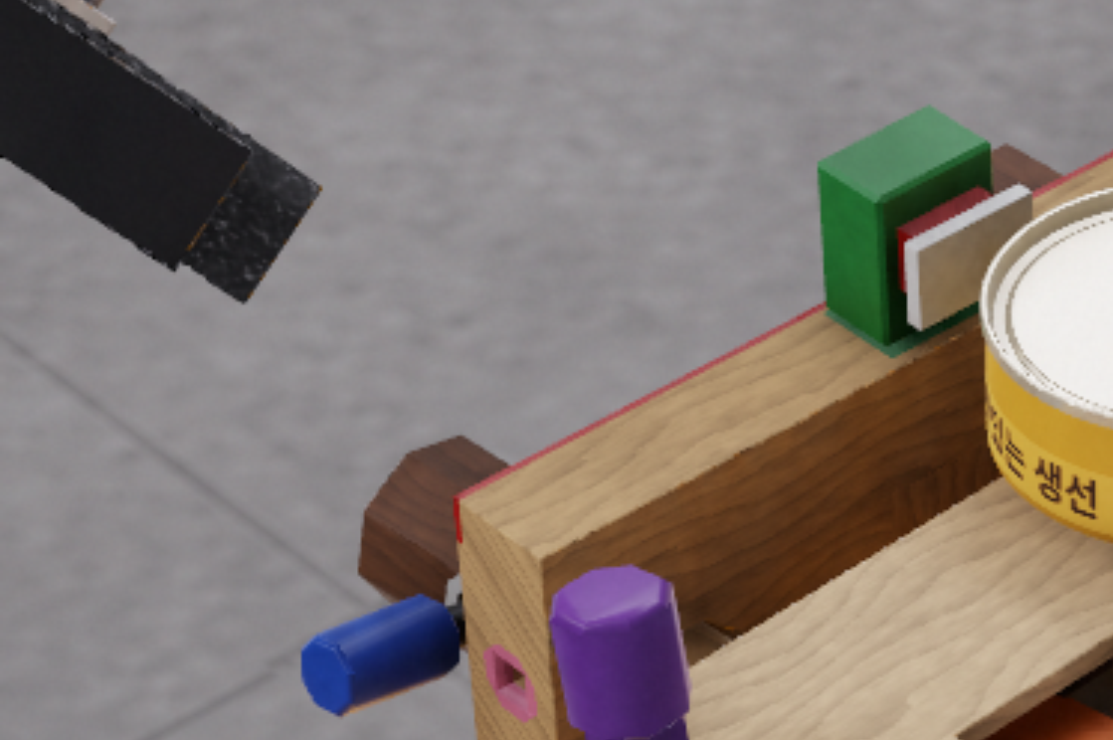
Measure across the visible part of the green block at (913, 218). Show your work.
Real size ~ 3.7 cm
Opposite edges: (872, 134), (959, 310)
Size in the image = sqrt((959 - 872)**2 + (310 - 134)**2) = 196 px
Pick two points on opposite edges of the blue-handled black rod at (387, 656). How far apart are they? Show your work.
Real size ~ 1.6 cm
Opposite edges: (370, 612), (402, 694)
Size in the image = sqrt((402 - 370)**2 + (694 - 612)**2) = 88 px
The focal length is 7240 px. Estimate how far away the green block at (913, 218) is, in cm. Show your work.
Distance = focal length * real size / size in the image = 7240 * 3.7 / 196 = 136.7 cm
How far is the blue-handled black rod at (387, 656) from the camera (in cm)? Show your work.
Distance = focal length * real size / size in the image = 7240 * 1.6 / 88 = 131.6 cm
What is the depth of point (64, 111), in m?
1.327
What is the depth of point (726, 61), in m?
3.246
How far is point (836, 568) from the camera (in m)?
1.348
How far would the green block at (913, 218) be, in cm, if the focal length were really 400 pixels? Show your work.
Distance = focal length * real size / size in the image = 400 * 3.7 / 196 = 7.6 cm
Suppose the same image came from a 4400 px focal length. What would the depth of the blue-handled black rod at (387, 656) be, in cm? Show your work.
Distance = focal length * real size / size in the image = 4400 * 1.6 / 88 = 80.0 cm
